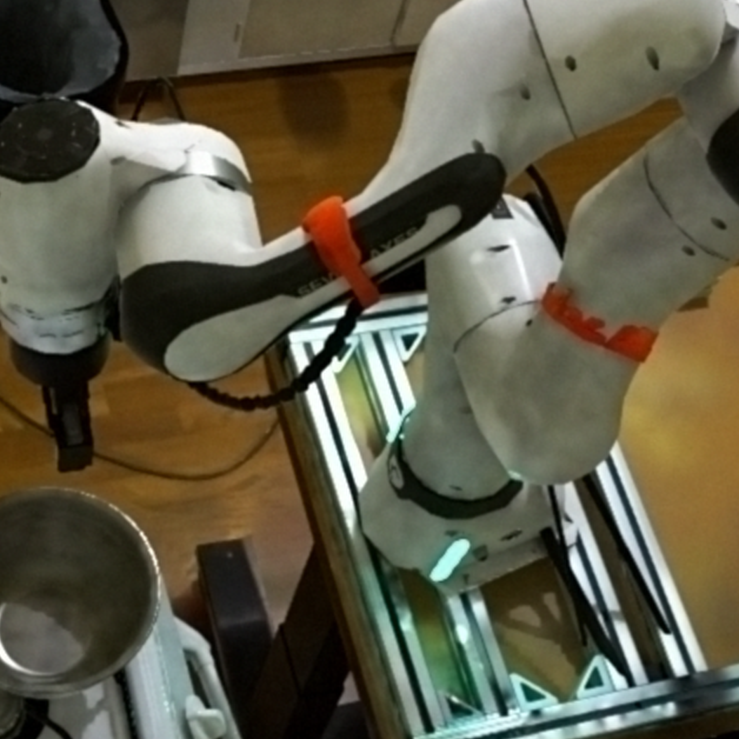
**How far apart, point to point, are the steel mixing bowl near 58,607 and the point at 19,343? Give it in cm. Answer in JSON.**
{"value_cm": 32}

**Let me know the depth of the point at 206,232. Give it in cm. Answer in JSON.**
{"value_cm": 105}

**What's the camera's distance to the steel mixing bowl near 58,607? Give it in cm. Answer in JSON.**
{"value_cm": 139}

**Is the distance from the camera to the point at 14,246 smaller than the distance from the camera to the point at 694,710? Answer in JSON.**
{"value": true}

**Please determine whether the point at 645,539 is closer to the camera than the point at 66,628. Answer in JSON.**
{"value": false}

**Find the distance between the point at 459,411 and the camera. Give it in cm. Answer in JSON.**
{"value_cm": 142}

